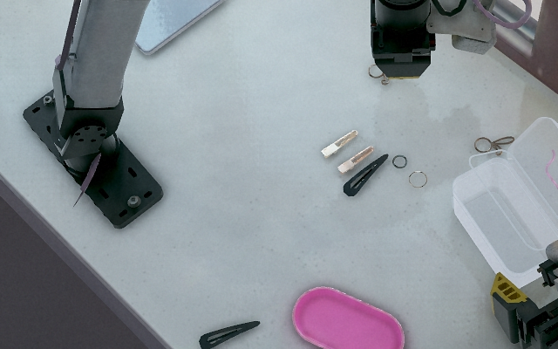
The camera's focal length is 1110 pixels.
Input: What's the distance from my viewpoint to the black hair clip at (x=252, y=325)? Tell me briefly.
Output: About 118.0 cm.
Input: What's the distance from my viewpoint to the spot at (x=74, y=139)? Tell me briefly.
Output: About 117.6 cm.
Input: What's the distance from my viewpoint to the pale pink hair clip at (x=350, y=166)? Tell me briefly.
Output: About 124.6 cm.
Input: What's the distance from my viewpoint to the spot at (x=343, y=138)? Tell me briefly.
Output: About 126.6 cm.
Input: What's the distance from my viewpoint to the spot at (x=367, y=336)? Tell me briefly.
Output: About 116.3 cm.
Input: What's the distance from my viewpoint to the cream-white hair clip at (x=325, y=152)? Tell me briefly.
Output: About 125.5 cm.
Input: How far into the scene is the spot at (x=550, y=277), counting from the camera? Answer in a sentence.
Output: The spot at (x=550, y=277) sits about 104.4 cm away.
Input: What's the camera depth reading for the spot at (x=317, y=318)? Tell me briefly.
Output: About 117.6 cm from the camera.
